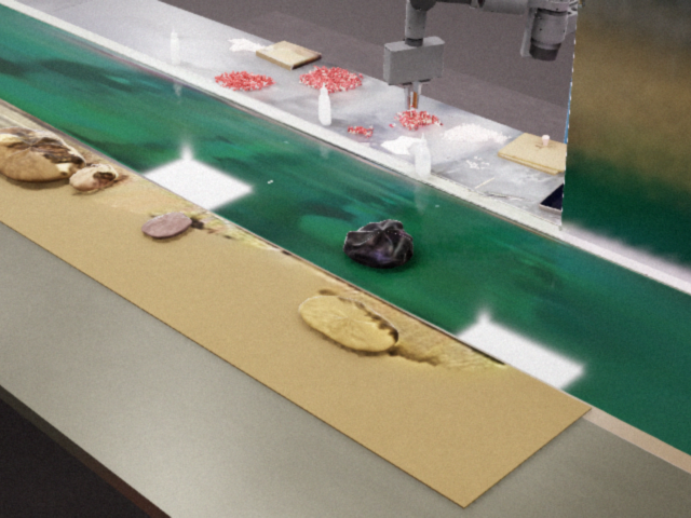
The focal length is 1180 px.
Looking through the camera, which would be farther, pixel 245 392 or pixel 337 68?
pixel 337 68

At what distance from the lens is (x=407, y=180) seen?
2.524 meters

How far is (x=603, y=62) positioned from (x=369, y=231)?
1.753 ft

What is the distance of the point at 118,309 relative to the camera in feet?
6.889

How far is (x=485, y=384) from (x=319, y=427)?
0.284 metres

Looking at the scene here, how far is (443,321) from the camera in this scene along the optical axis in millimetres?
2066

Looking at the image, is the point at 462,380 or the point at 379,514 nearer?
the point at 379,514

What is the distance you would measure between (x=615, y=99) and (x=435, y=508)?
33.77 inches

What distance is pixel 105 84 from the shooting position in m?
2.994

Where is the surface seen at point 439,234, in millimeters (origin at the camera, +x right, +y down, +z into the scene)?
(187, -48, 2325)

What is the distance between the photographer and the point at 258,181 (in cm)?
252.7

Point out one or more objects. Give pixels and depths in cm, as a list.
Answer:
- green conveyor belt (634, 326): 204.5 cm

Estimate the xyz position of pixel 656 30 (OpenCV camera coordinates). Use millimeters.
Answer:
(528, -387, 1990)

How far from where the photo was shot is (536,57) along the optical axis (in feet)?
8.693

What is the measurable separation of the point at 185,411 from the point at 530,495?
1.813 ft

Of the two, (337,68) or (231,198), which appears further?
(337,68)

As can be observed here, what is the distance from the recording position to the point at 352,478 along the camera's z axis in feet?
5.614

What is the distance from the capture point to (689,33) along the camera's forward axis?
6.396ft
